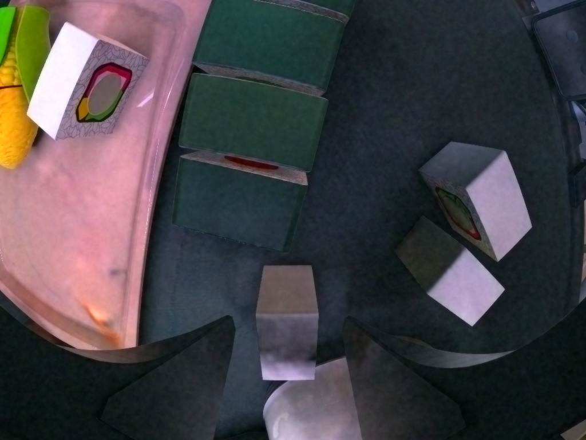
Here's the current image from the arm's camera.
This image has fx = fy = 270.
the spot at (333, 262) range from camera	0.123 metres
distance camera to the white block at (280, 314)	0.088 metres
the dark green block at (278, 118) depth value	0.067 metres
